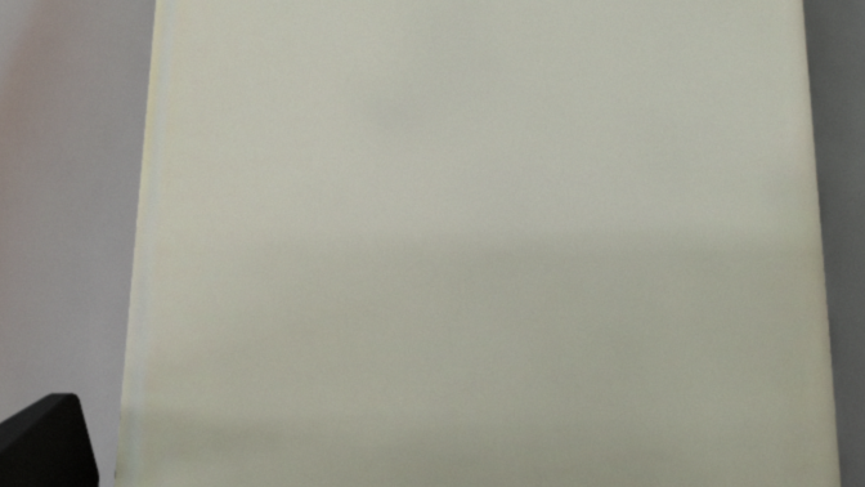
[request] You're trying to reach the surface at (775, 269). Move left or right?
[reply] Right.
[request] To point my fingers straight at the surface at (775, 269), up or down in my image?
[reply] Up.
